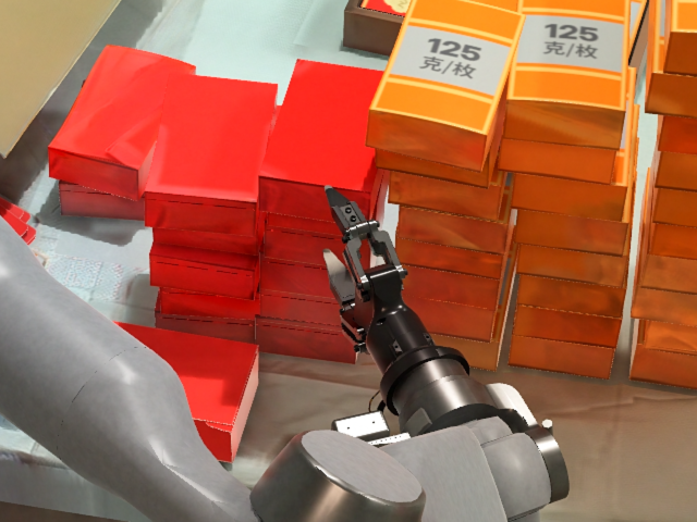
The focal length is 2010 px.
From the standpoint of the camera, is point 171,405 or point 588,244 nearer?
point 171,405

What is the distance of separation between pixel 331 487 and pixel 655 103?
2.017ft

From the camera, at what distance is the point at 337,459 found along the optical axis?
1.154 meters

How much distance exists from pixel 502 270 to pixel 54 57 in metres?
0.523

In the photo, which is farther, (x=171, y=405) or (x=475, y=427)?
(x=475, y=427)

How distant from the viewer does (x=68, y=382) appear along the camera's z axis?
1.206m

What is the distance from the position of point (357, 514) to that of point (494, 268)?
0.692 meters

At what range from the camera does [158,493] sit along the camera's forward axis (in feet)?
3.845

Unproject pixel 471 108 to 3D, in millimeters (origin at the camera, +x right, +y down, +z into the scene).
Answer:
(99, -124, 1631)

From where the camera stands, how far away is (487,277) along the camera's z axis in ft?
5.929

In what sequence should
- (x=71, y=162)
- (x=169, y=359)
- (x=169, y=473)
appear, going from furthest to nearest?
(x=71, y=162)
(x=169, y=359)
(x=169, y=473)

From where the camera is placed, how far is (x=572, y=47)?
168.2cm

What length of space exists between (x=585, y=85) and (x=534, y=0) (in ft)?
0.377

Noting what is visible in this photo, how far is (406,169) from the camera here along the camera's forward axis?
1703 mm

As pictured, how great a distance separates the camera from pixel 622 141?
174.1 centimetres

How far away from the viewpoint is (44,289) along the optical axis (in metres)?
1.249

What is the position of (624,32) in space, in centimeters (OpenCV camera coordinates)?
(23.4, -19.4, 170.1)
